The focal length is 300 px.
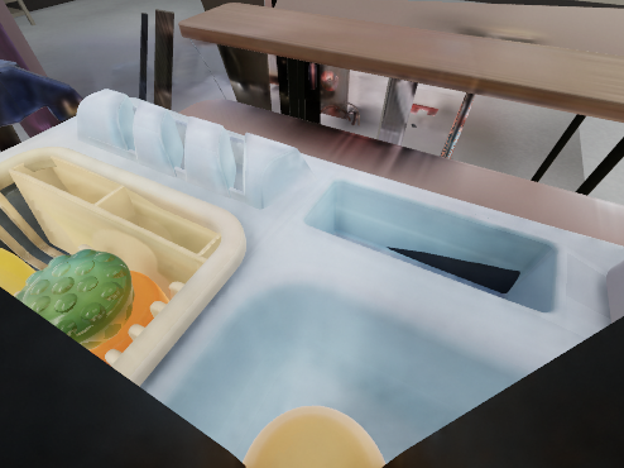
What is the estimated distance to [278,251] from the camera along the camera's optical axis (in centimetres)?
11.5

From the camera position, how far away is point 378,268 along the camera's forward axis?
11.1 cm

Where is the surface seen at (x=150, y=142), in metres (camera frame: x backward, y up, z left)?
(-0.139, 0.042, 0.074)

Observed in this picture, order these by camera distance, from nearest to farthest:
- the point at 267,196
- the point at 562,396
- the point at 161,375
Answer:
1. the point at 562,396
2. the point at 161,375
3. the point at 267,196

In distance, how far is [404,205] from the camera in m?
0.140

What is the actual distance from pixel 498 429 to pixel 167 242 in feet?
0.362

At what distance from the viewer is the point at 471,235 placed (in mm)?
135

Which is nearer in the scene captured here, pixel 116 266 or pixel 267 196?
pixel 116 266

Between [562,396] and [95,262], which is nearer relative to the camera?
[562,396]

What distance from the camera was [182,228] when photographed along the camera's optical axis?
0.429ft

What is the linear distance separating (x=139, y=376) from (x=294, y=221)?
74mm

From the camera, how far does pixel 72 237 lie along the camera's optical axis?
0.469 ft

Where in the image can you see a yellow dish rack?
(159, 225)

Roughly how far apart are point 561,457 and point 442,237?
13.2cm

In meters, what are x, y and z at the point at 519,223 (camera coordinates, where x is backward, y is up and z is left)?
(-0.127, 0.004, -0.086)

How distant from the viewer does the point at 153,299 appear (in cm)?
10.9

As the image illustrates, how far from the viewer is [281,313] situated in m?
0.117

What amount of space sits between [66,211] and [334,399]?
0.468 feet
